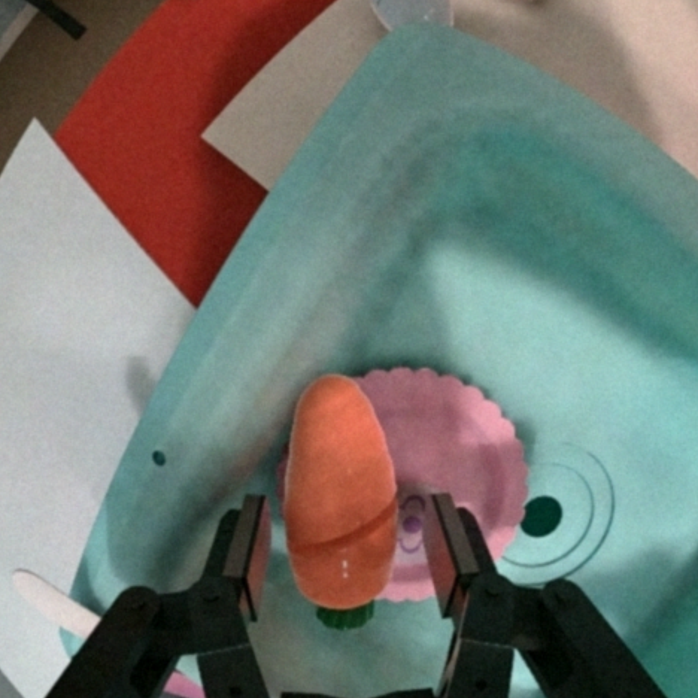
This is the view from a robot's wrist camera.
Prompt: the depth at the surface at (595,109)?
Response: 3.0 inches.

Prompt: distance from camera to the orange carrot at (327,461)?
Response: 4.5 inches.

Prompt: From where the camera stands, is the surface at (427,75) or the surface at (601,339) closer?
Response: The surface at (427,75).

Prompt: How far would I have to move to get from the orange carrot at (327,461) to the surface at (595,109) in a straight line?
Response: 4.6 inches.

